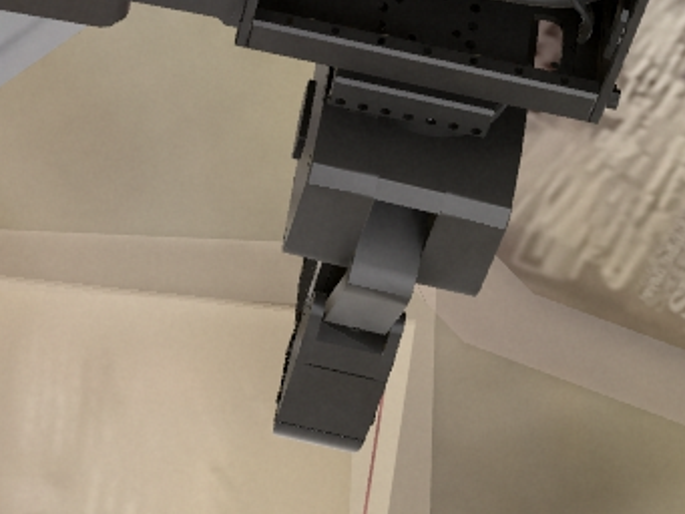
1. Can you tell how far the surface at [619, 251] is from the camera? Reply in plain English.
Somewhere near 1.099 metres.
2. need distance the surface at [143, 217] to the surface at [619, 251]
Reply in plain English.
I get 0.155 metres.
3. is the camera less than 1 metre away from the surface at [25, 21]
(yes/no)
no
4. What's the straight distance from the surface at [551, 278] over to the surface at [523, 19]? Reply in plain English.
The distance is about 0.213 metres.
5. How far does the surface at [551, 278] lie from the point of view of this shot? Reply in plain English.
Depth: 1.095 metres.
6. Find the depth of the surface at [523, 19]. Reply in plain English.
Estimated at 0.894 metres.
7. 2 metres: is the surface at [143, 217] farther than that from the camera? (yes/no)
no
